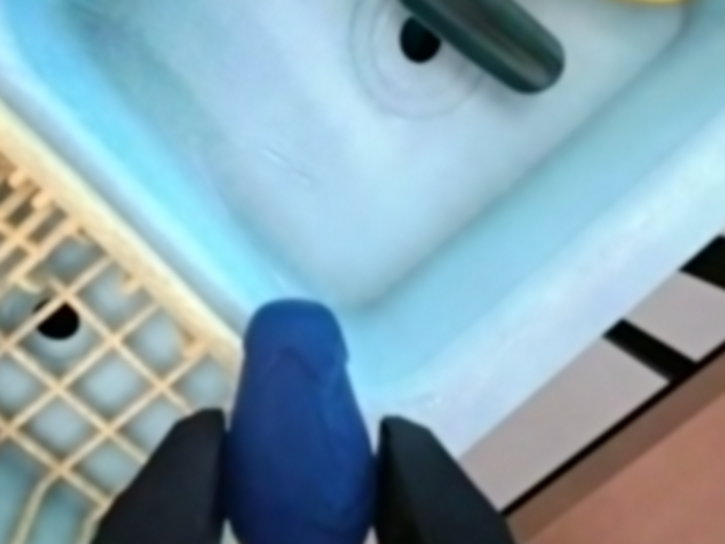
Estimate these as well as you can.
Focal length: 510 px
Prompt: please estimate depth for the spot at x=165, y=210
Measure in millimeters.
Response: 129mm

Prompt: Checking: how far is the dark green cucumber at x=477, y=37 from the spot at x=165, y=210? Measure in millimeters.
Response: 119mm

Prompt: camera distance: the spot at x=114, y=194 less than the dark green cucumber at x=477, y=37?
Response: yes

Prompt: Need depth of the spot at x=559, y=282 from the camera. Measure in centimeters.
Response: 17.8cm

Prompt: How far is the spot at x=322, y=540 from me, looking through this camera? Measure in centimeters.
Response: 10.8cm

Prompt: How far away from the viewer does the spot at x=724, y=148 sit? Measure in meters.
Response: 0.176m

